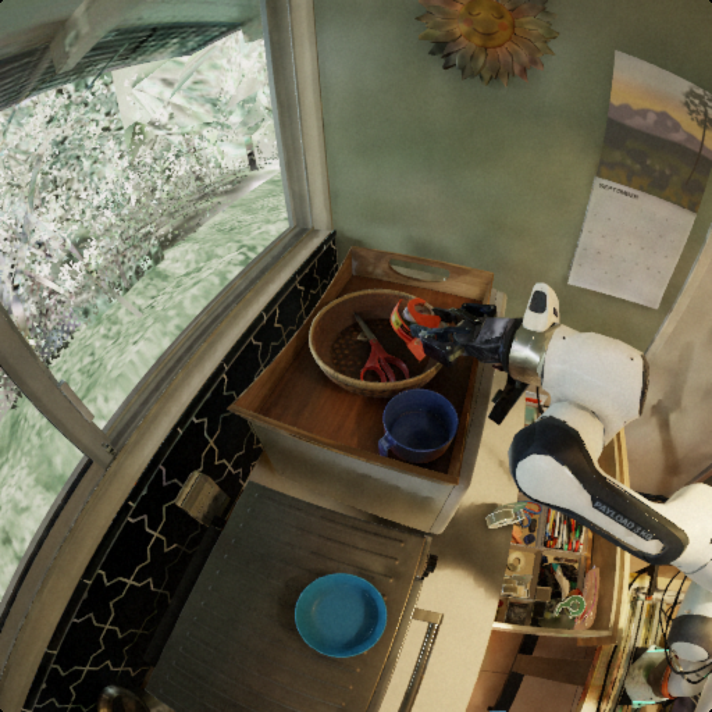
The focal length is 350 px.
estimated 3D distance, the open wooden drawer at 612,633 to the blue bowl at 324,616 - 75.0 cm
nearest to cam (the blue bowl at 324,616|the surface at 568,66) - The blue bowl at 324,616
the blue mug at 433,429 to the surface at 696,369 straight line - 108.8 cm
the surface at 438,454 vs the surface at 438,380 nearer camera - The surface at 438,454
